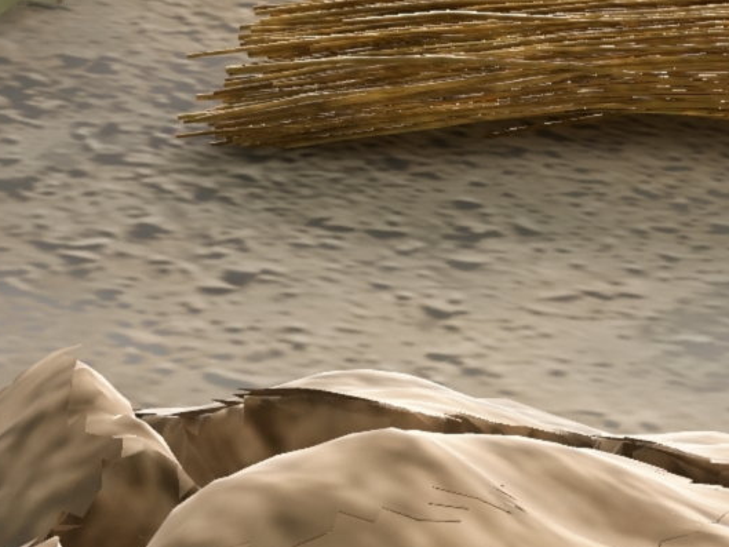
[request] how far between pixel [243, 8] and pixel [301, 156]
I need it in inches.
[reply] 3.5 inches
[request] Straight-line distance, pixel [352, 380] to pixel [669, 515], in inches?
[reply] 4.2 inches
[request] What depth does the camera see pixel [301, 156] at, in inches?
[reply] 24.3 inches
[request] what depth is pixel [124, 31] at
I need it in inches.
[reply] 26.9 inches
[request] So how far away from us is pixel [576, 141] in this picture, in inches?
[reply] 25.1 inches
[request] What's the range from the camera to pixel [669, 515], in inches?
[reply] 14.8 inches
